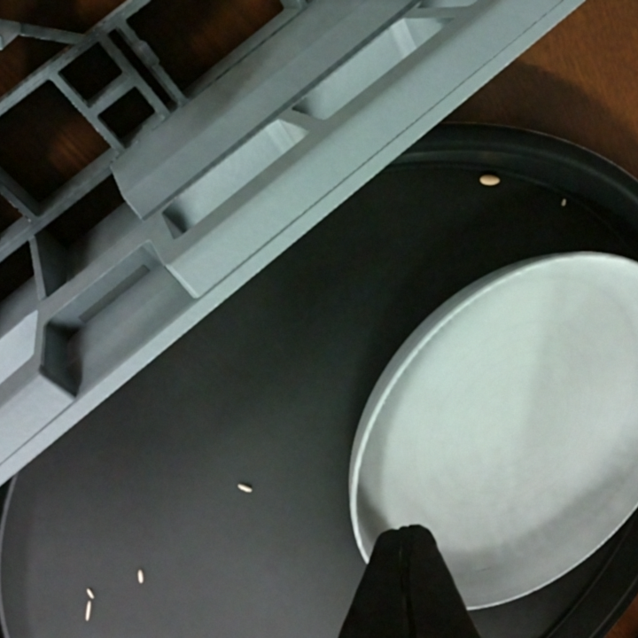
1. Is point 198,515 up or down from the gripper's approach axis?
For pointing at point 198,515, the required vertical shift in gripper coordinates is down.
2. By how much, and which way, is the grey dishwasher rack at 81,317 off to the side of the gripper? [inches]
Just about 2.7 in left.
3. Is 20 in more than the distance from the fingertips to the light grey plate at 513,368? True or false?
true
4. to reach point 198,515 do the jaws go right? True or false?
false
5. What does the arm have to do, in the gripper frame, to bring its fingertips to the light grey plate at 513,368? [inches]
Shift 2.1 in right, 3.2 in down and 7.8 in forward.
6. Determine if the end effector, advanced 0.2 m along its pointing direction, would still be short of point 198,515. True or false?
false
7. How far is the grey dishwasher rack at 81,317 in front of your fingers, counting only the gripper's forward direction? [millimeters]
61 mm along the approach axis.
